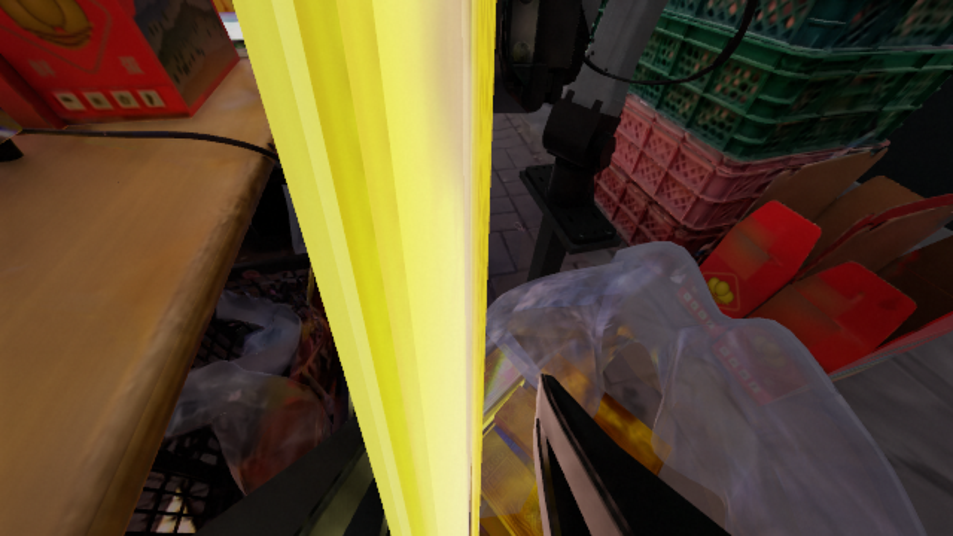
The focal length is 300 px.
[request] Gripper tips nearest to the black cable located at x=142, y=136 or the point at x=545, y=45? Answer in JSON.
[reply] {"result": "point at x=545, y=45"}
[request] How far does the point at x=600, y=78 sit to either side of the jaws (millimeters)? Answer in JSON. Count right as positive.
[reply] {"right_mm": 138}
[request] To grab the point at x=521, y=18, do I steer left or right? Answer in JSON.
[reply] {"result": "right"}
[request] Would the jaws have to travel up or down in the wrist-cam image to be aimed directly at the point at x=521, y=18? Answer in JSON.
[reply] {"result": "up"}
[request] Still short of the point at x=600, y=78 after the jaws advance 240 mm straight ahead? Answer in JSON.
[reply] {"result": true}
